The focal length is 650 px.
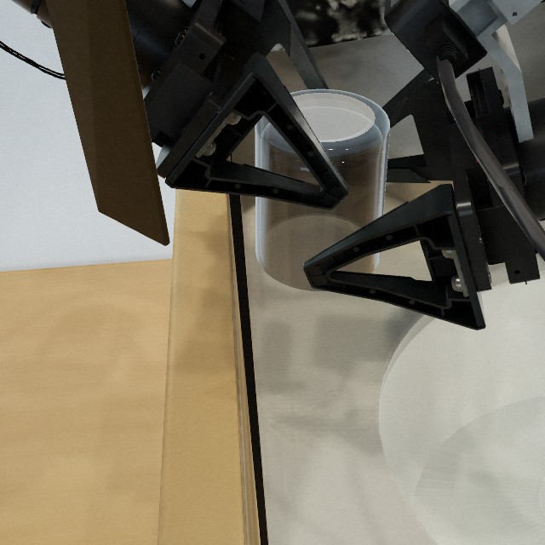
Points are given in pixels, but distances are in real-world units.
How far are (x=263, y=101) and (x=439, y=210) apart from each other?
3.36 inches

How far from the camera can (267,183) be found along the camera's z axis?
299 mm

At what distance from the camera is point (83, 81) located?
0.654 ft

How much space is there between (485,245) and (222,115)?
0.127 meters

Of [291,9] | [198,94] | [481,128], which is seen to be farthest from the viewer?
[291,9]

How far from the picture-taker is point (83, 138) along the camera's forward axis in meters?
0.219

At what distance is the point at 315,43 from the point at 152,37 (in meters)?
0.208

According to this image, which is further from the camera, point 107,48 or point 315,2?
point 315,2

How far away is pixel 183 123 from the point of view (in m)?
0.274

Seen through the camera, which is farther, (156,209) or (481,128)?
(481,128)

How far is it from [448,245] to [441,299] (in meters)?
0.037

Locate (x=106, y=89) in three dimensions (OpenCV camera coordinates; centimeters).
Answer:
(-4.9, -5.5, 19.4)

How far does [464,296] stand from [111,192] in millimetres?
154

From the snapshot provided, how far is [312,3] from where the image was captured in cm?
43.7

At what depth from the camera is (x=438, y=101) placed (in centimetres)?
35.4

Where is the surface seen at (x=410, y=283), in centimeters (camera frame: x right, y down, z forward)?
(6.4, 0.5, 30.3)

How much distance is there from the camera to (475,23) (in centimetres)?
26.0

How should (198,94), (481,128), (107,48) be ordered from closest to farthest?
(107,48), (198,94), (481,128)

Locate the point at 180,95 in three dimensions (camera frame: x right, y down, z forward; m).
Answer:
(-0.037, -0.072, 0.266)

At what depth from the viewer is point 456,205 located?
0.253 metres

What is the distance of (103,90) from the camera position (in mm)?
196

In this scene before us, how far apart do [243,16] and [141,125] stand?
11.3cm

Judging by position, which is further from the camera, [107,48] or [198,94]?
[198,94]
